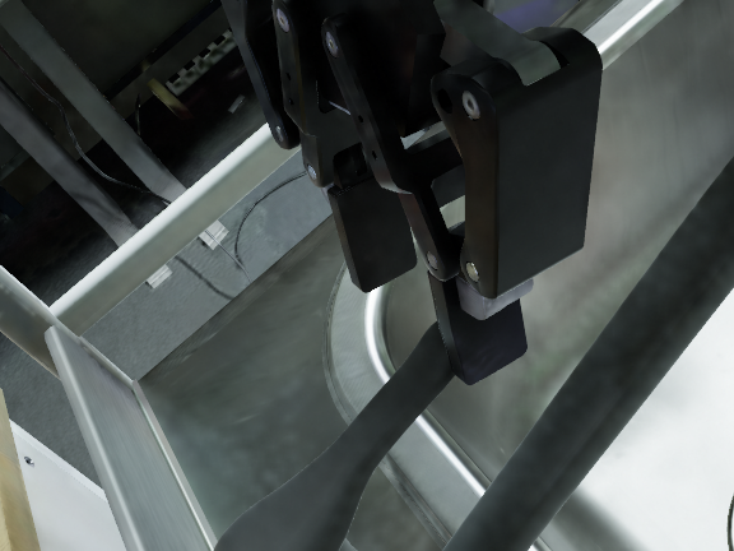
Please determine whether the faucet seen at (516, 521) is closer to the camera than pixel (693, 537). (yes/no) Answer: Yes.
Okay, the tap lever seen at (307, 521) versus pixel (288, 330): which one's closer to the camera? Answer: The tap lever seen at (307, 521).
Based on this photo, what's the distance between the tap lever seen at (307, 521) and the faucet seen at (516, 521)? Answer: Approx. 7.0 centimeters.
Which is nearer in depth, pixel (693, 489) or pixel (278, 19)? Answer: Pixel (278, 19).
